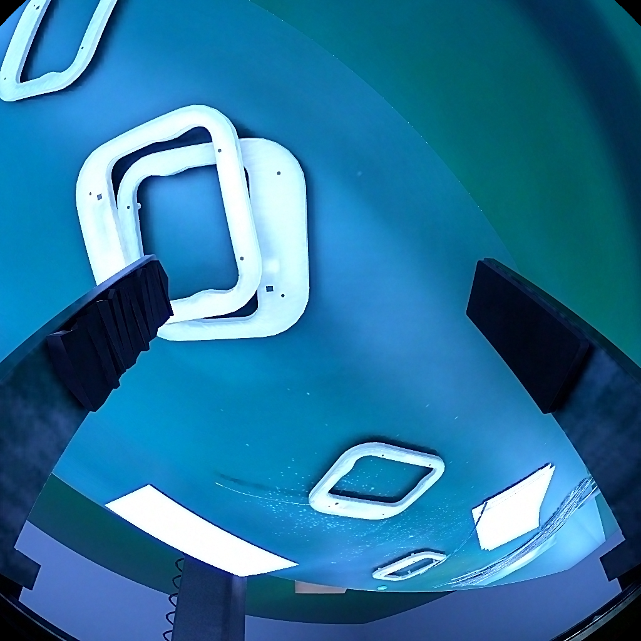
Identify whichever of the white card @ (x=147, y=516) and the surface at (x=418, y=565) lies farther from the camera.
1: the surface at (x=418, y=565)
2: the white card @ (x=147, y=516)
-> 1
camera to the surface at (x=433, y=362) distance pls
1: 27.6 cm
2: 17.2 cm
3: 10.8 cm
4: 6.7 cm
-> 2
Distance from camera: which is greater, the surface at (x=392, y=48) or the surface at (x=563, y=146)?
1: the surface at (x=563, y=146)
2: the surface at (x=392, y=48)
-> 1
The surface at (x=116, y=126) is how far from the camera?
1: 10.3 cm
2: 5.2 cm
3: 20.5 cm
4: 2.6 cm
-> 1
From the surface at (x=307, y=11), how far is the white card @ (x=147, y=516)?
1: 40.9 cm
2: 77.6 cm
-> 1
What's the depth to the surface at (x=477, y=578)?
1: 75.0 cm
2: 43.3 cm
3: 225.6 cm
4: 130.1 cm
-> 2
